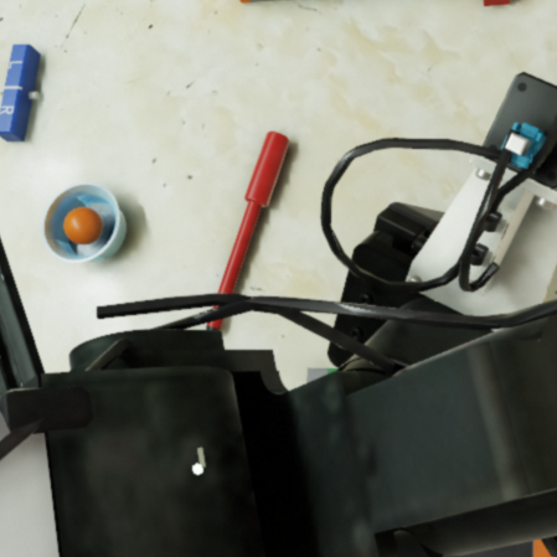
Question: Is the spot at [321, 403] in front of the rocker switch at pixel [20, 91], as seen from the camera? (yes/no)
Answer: Yes.

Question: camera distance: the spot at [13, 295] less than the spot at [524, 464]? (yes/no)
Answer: No.

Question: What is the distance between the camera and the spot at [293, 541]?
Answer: 245 millimeters.

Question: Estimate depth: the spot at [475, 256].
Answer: 295 millimeters.

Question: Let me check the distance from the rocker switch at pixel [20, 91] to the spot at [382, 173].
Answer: 232 millimeters.

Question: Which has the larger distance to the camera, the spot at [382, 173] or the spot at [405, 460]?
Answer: The spot at [382, 173].

